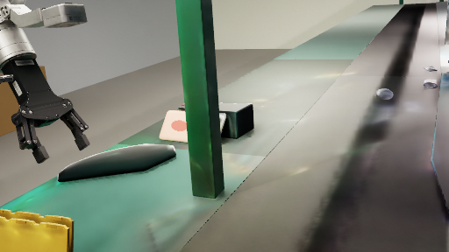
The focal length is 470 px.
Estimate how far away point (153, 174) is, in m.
0.99
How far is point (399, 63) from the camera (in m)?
2.06
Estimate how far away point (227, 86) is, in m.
1.82
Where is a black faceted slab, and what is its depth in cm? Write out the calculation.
Position in the image: (112, 162)
Endpoints: (59, 171), (175, 152)
Span in pixels = sqrt((175 - 59)^2 + (171 - 152)^2) = 118 px
Real span ≈ 25.2 cm
Distance = focal length * real span / span in pixels = 470 * 25.2 / 118 = 100.4 cm
